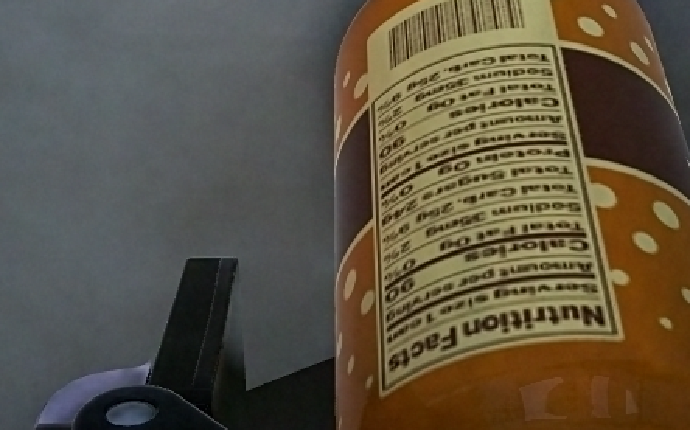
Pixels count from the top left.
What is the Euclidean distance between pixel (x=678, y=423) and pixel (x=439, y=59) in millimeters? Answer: 68
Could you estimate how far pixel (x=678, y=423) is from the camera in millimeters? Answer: 135
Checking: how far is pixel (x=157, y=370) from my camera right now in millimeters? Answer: 129
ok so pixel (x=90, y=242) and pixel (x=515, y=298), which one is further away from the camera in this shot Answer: pixel (x=90, y=242)
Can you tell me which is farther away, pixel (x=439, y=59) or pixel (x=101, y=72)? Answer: pixel (x=101, y=72)
